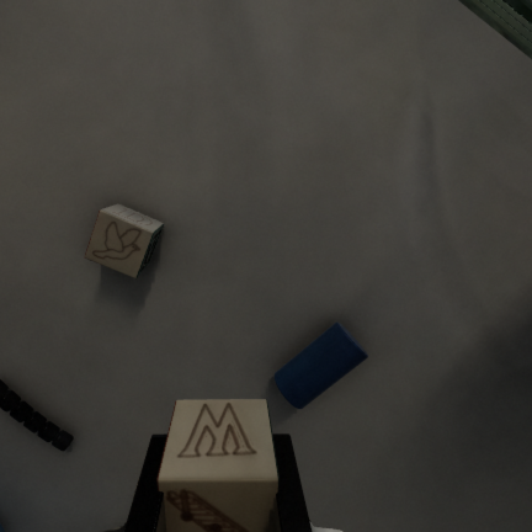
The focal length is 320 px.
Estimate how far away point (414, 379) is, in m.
0.237
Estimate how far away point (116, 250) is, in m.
0.177
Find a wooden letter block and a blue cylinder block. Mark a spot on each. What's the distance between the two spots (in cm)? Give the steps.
Wooden letter block: pixel (198, 477), depth ≈ 8.0 cm
Blue cylinder block: pixel (314, 363), depth ≈ 20.5 cm
Offset in the image plane ≈ 6.2 cm
Depth offset = 20.5 − 8.0 = 12.5 cm
Straight-line distance = √(offset in the image plane² + depth offset²) = √(6.2² + 12.5²) = 14.0 cm
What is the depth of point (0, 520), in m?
0.280
